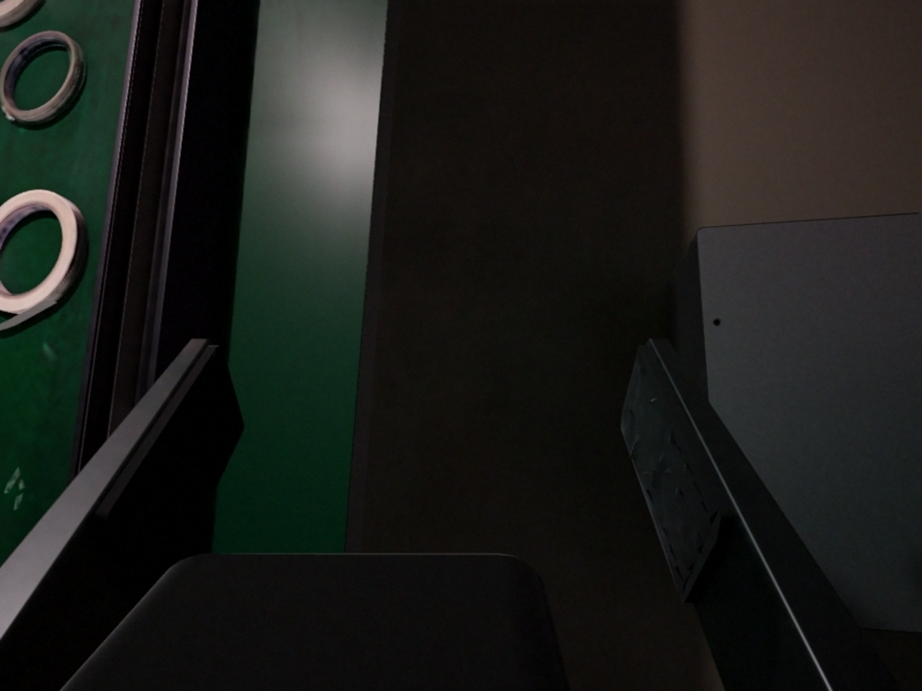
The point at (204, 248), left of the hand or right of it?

I'm going with left.

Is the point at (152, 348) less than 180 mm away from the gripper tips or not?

no

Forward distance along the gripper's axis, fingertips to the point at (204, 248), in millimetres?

Estimated 267 mm.

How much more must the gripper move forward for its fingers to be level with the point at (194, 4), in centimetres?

The point at (194, 4): 37.1 cm.

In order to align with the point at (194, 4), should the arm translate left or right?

For the point at (194, 4), it's left.

